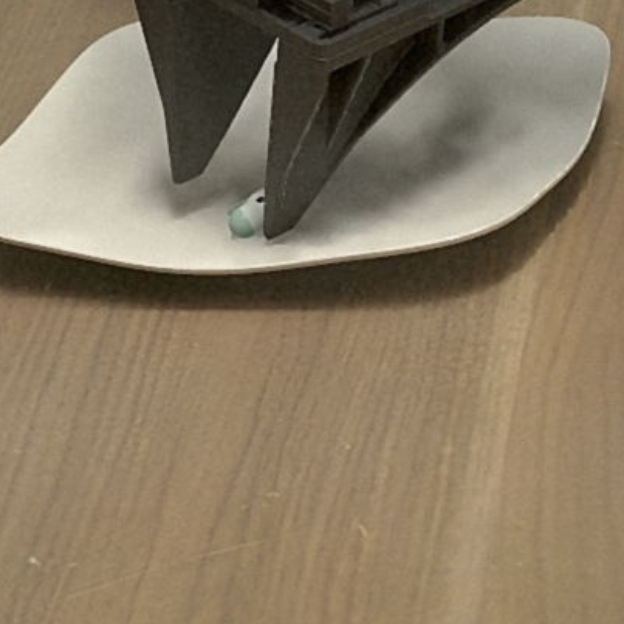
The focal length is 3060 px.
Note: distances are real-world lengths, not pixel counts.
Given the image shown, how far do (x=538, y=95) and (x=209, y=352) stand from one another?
19.3 centimetres

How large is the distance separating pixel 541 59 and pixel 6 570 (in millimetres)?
355

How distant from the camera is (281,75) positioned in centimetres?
98.7

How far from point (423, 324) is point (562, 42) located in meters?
0.192

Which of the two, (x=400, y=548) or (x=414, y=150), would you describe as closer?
(x=400, y=548)

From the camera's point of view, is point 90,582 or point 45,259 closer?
point 90,582

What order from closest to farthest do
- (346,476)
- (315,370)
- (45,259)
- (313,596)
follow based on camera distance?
(313,596) < (346,476) < (315,370) < (45,259)

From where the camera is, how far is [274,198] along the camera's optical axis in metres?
1.015

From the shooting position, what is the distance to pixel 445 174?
1.074 m

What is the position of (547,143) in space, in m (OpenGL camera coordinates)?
(0.083, 0.059, -1.076)

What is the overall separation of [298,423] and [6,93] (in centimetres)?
32.5

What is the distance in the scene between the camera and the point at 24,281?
105.4 centimetres

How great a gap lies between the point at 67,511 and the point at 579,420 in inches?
6.14

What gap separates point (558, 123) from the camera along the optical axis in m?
1.088

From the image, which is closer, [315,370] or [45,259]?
[315,370]

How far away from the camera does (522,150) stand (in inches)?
42.37

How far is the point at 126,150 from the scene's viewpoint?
112.3 centimetres

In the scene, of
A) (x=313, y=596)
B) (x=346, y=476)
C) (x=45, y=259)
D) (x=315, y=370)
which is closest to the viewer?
(x=313, y=596)

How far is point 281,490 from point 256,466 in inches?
0.69

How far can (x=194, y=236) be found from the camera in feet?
3.431

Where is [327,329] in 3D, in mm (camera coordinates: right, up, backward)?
(5, -6, -995)

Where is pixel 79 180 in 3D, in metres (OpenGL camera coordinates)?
(-0.083, 0.047, -1.097)

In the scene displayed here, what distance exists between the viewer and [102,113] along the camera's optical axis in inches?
45.17
